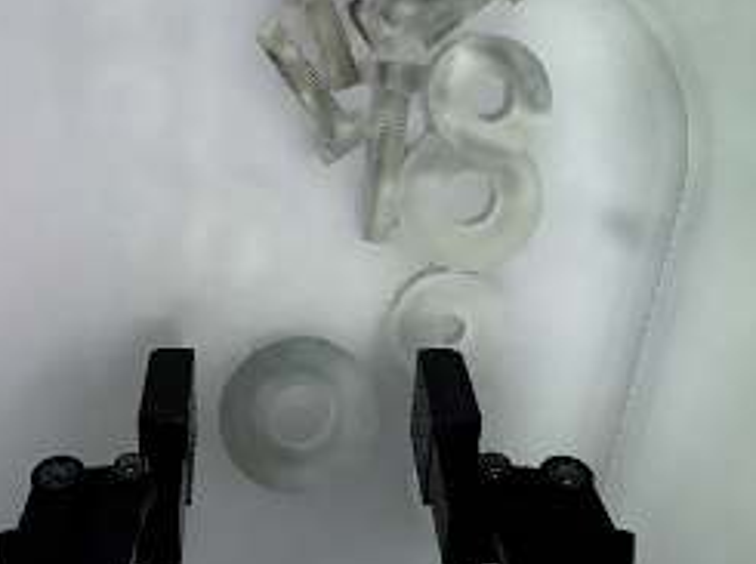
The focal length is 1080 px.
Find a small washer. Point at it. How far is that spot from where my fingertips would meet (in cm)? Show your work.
Where the fingertips would meet: pixel (305, 403), depth ~ 17.9 cm
Small washer: pixel (461, 300), depth ~ 19.3 cm
Forward = object depth - fingertip depth = 19.3 - 17.9 = 1.4 cm
Right of the fingertips ~ 2.8 cm
Down from the fingertips ~ -1.5 cm
Straight-line distance = sqrt(forward**2 + right**2 + down**2) = sqrt(1.4**2 + 2.8**2 + (-1.5)**2) = 3.5 cm
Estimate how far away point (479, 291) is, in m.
0.193
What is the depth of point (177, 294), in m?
0.195
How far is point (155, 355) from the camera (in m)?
0.175
